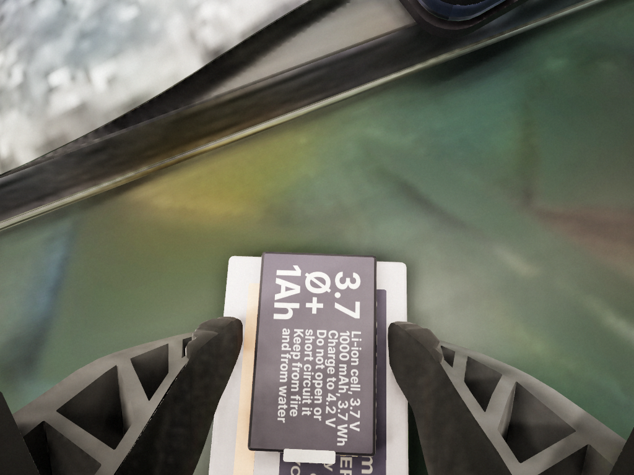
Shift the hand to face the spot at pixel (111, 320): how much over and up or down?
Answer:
2.4 in left and 0.0 in up
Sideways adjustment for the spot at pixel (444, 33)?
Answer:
1.4 in right
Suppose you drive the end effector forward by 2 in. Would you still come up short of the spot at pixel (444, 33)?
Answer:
no
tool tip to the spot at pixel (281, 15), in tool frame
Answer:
0.4 in left, 3.4 in up and 0.7 in forward
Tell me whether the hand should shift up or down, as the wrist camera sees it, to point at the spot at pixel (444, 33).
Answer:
up
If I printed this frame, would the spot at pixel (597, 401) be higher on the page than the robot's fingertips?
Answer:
no
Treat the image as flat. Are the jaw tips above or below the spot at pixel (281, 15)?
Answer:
below
